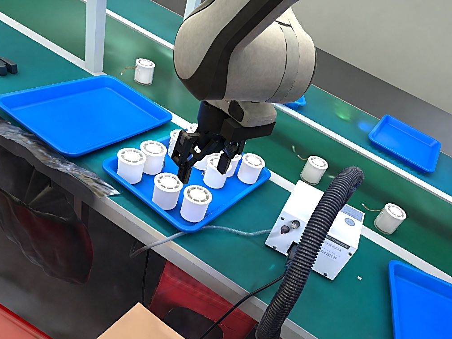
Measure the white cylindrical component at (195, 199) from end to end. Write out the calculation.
Actual size ≈ 7.5 cm
Opposite edges: (186, 220), (201, 186)
Apparent size = √((201 - 186)² + (220 - 186)²) = 37 px
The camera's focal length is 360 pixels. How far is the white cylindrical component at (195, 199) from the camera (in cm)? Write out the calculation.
Distance = focal length × actual size / apparent size = 360 × 7.5 / 37 = 73.0 cm
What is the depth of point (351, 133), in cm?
131.7
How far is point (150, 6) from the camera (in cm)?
167.5
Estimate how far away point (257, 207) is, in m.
0.832
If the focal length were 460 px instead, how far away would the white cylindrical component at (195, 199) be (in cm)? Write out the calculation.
Distance = focal length × actual size / apparent size = 460 × 7.5 / 37 = 93.2 cm
